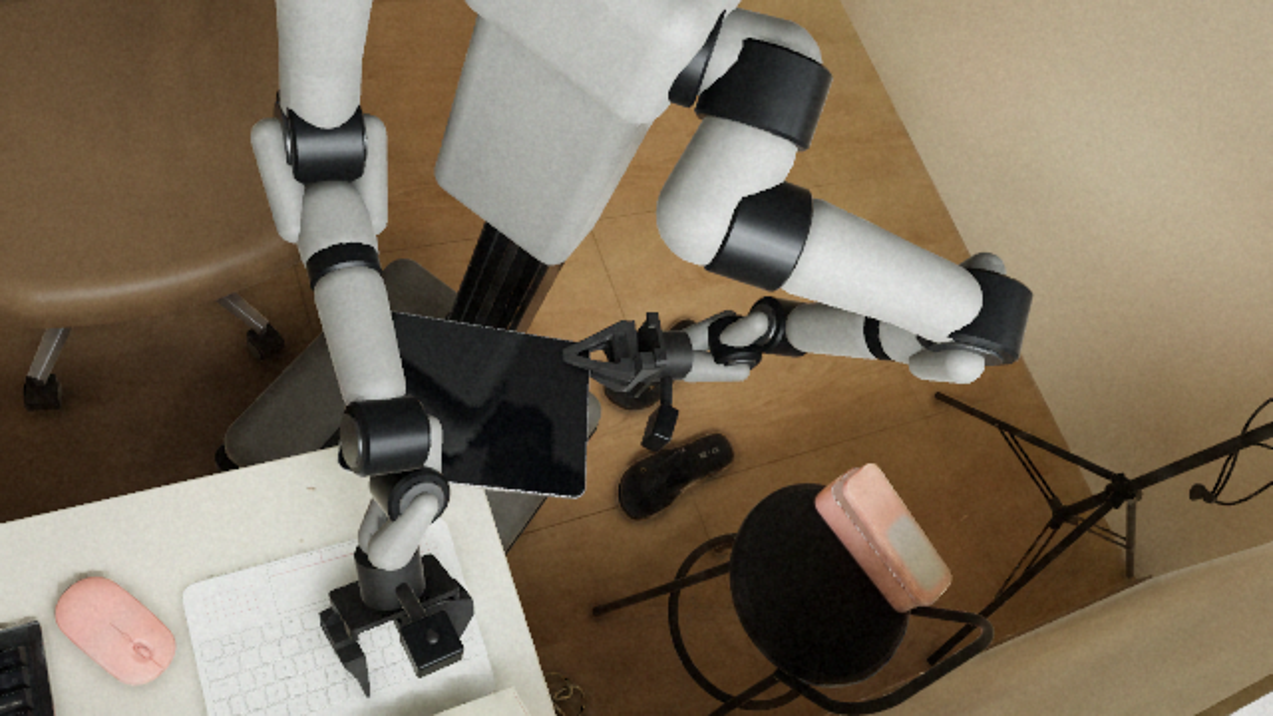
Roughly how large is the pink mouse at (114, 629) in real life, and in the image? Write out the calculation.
Physical size ≈ 11.4 cm
Edge pixels: (65, 588), (164, 671)
Size in the image = √((164 − 65)² + (671 − 588)²) = 129 px
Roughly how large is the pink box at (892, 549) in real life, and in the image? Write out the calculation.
Physical size ≈ 22.6 cm
Edge pixels: (839, 477), (932, 602)
Size in the image = √((932 − 839)² + (602 − 477)²) = 156 px
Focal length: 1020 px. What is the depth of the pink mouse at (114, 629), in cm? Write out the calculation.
Distance from the camera = focal length × physical size ÷ size in the image = 1020 × 11.4 ÷ 129 = 90.1 cm
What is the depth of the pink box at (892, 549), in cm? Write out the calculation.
Distance from the camera = focal length × physical size ÷ size in the image = 1020 × 22.6 ÷ 156 = 147.8 cm
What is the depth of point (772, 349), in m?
1.117
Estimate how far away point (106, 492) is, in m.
1.682
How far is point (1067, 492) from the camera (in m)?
2.354
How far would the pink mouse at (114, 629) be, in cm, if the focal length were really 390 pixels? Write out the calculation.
Distance from the camera = focal length × physical size ÷ size in the image = 390 × 11.4 ÷ 129 = 34.5 cm
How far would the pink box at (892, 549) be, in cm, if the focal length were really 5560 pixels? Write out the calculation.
Distance from the camera = focal length × physical size ÷ size in the image = 5560 × 22.6 ÷ 156 = 805.5 cm
